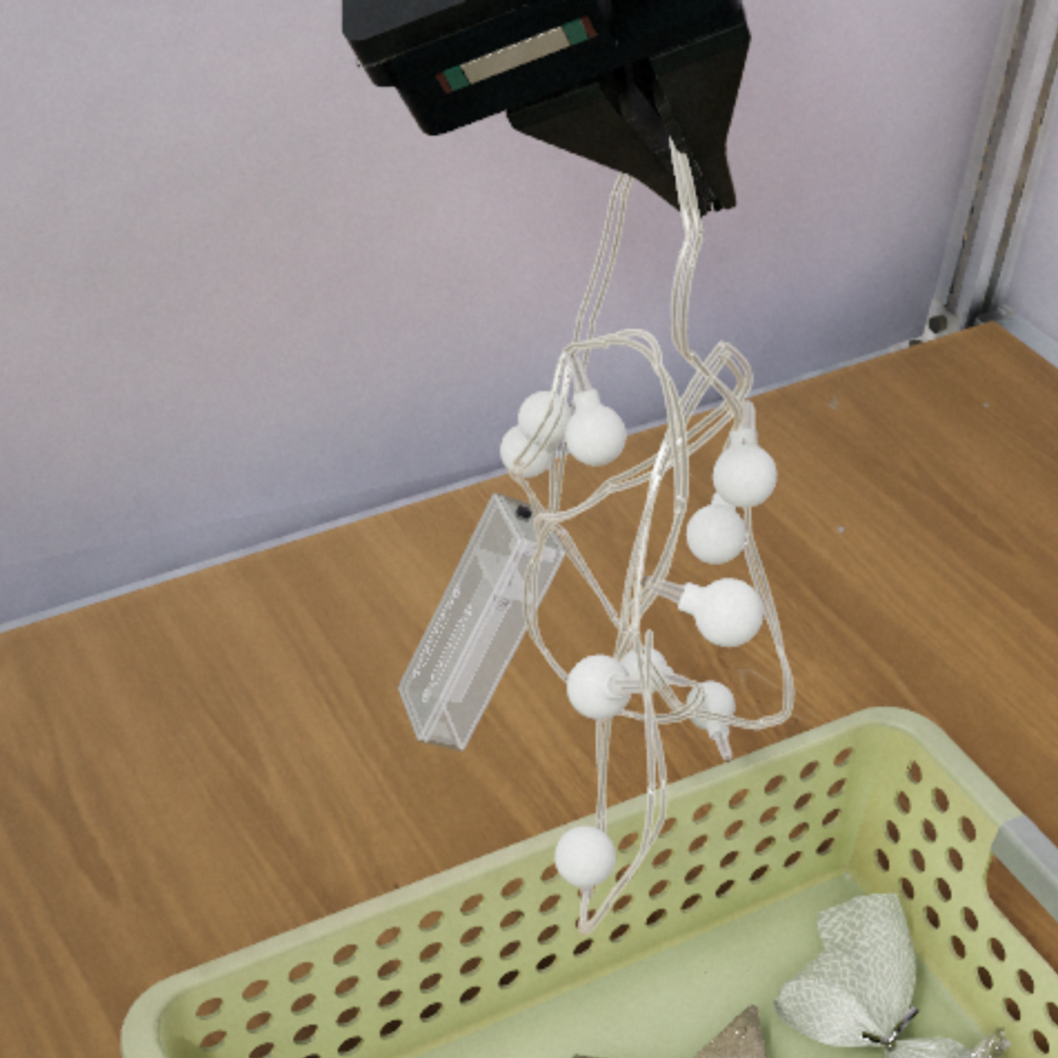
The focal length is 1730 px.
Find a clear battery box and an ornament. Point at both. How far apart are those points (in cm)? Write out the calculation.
Clear battery box: at (456, 656), depth ≈ 53.8 cm
Ornament: at (874, 967), depth ≈ 61.6 cm
Difference in the image plane ≈ 18.3 cm
Depth difference = 61.6 - 53.8 = 7.8 cm
Total distance = √(difference in the image plane² + depth difference²) = √(18.3² + 7.8²) = 19.9 cm
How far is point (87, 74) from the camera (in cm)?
67.1
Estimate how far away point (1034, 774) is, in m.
0.71
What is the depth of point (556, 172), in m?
0.82
